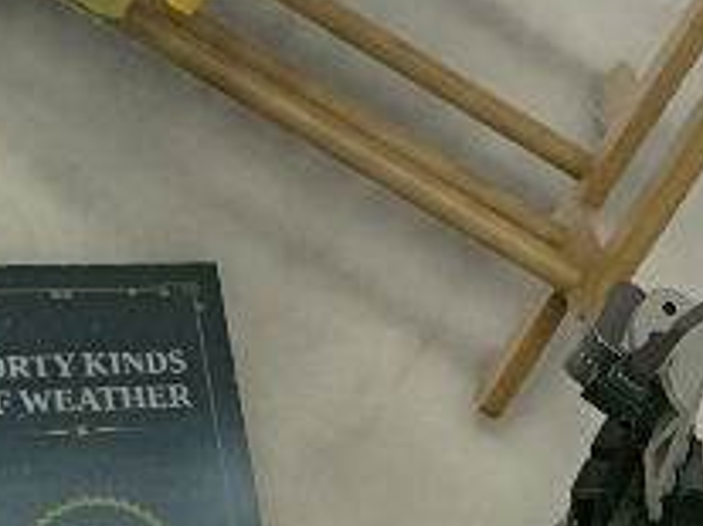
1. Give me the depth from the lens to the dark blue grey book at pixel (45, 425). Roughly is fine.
approximately 96cm
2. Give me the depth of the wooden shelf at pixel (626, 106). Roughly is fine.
approximately 109cm
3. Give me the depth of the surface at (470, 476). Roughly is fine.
approximately 105cm
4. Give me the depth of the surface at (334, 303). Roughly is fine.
approximately 106cm
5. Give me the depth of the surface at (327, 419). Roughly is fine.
approximately 103cm
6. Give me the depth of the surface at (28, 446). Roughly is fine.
approximately 95cm
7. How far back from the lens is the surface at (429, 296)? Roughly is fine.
approximately 108cm
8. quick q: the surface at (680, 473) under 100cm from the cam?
yes
